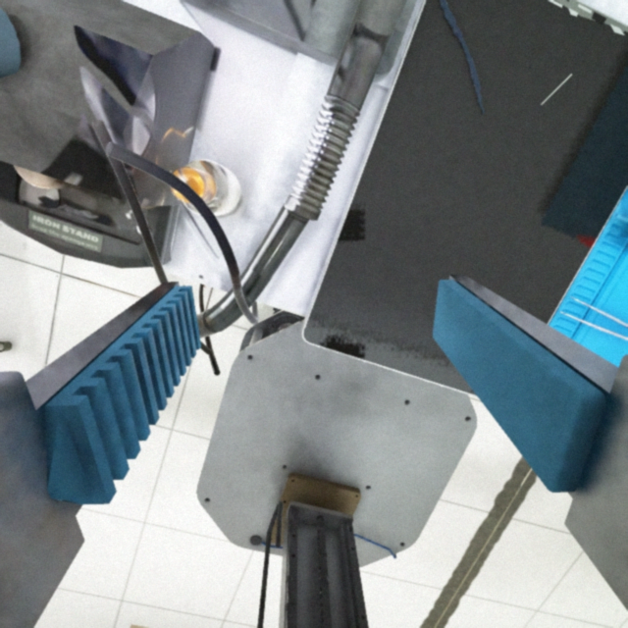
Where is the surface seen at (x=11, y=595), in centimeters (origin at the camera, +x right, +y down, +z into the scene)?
(-3.1, 2.9, 3.7)

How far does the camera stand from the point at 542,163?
0.23 metres

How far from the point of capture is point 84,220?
0.22 m

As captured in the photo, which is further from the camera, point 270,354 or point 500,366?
point 270,354

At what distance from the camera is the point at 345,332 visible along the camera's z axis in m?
0.26

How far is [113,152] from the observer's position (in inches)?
4.29

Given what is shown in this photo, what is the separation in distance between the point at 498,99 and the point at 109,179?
0.22 metres

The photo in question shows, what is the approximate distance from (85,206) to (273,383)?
541 mm

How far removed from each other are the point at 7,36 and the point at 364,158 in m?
0.17

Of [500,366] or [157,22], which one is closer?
[500,366]

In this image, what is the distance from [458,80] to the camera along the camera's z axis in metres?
0.21

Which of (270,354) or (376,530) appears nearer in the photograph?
(270,354)

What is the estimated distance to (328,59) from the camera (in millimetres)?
203

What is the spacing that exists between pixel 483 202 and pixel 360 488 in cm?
73.7

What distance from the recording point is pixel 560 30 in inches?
8.00

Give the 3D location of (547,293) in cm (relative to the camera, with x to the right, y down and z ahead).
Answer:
(16.3, -1.4, 25.1)

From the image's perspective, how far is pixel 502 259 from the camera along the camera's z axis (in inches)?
9.55
